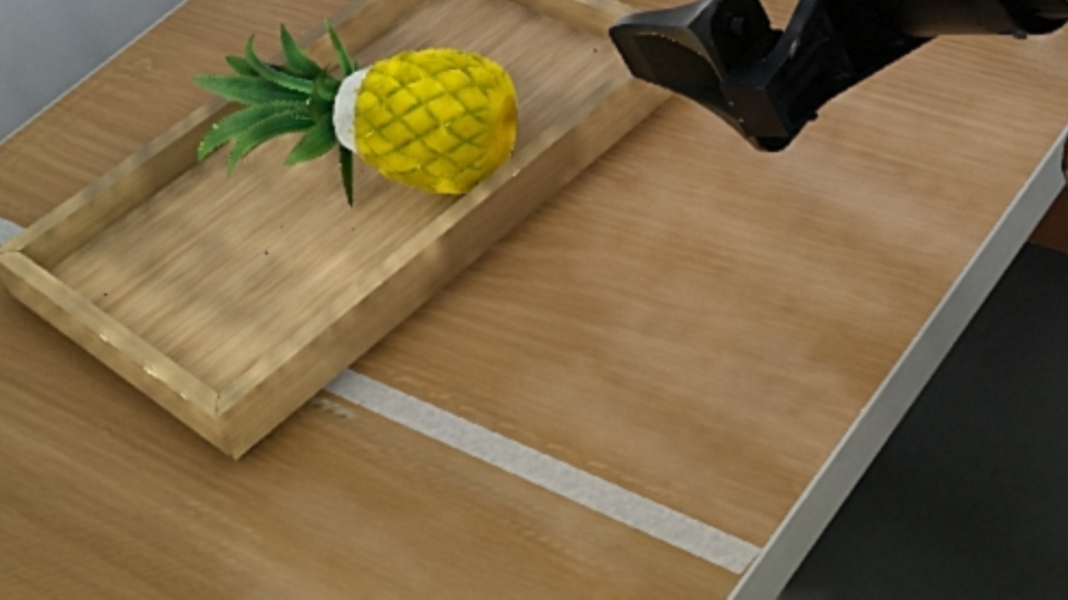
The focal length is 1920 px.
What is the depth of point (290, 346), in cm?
71.2
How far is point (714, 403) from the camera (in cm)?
69.5
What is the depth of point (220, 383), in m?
0.729
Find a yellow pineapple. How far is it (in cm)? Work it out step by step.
Location: (429, 116)
Edge pixels: (193, 78), (511, 152)
Size in pixels = sqrt((511 - 193)**2 + (152 - 78)**2) = 326 px
Actual size ~ 13.4 cm
Distance = focal length * actual size / size in pixels = 1920 * 13.4 / 326 = 78.9 cm
